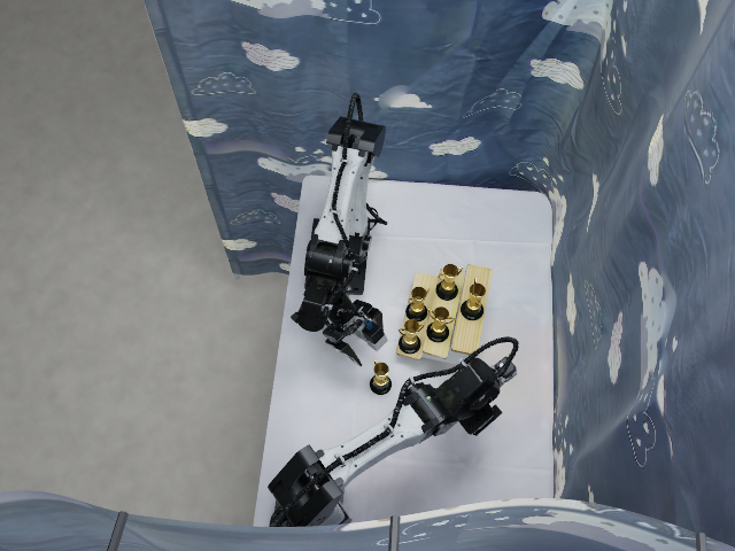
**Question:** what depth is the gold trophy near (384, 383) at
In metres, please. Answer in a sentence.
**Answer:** Seen from the camera, the gold trophy near (384, 383) lies at a depth of 1.75 m.

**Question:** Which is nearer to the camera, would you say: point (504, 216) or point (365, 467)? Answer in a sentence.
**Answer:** The nearer to the camera, of point (504, 216) and point (365, 467), is point (365, 467).

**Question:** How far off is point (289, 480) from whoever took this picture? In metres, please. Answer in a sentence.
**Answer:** Along the camera's viewing axis, point (289, 480) is 1.26 m out.

